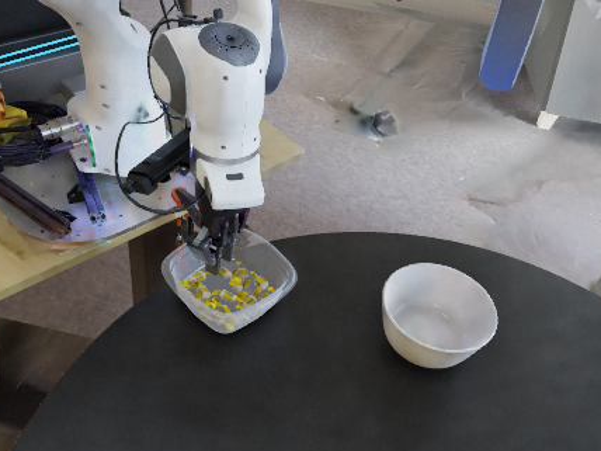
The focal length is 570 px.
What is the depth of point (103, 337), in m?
0.80
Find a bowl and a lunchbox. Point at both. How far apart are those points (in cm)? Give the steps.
Bowl: pixel (433, 336), depth: about 84.7 cm
Lunchbox: pixel (177, 262), depth: about 85.1 cm
Gap in the image plane: about 39.4 cm
Depth gap = 85.1 - 84.7 = 0.4 cm
Total distance = sqrt(gap in the image plane^2 + depth gap^2) = sqrt(39.4^2 + 0.4^2) = 39.4 cm
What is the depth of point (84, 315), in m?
1.73
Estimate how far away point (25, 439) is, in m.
0.68
